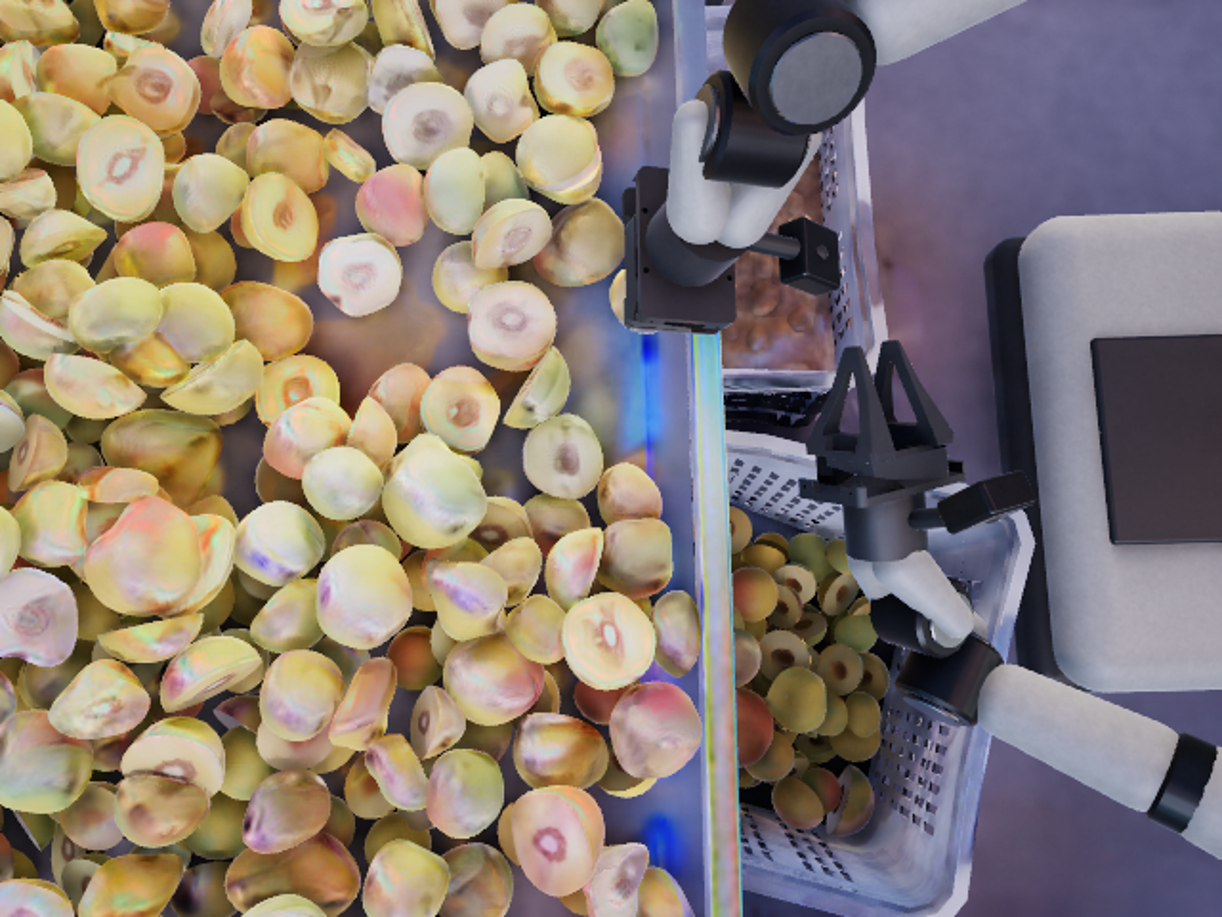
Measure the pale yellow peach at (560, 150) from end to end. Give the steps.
True size ≈ 5.8 cm
Edge pixels: (517, 147), (595, 153)
Size in the image = √((595 - 517)² + (153 - 147)²) = 78 px
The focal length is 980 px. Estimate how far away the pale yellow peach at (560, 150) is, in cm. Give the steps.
Depth = focal length × true size / size in the image = 980 × 5.8 / 78 = 72.9 cm
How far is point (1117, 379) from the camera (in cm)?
93.8
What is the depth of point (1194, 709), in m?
1.08
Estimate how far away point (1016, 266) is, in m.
1.05
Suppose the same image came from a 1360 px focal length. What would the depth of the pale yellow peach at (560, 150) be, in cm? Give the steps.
Depth = focal length × true size / size in the image = 1360 × 5.8 / 78 = 101.1 cm
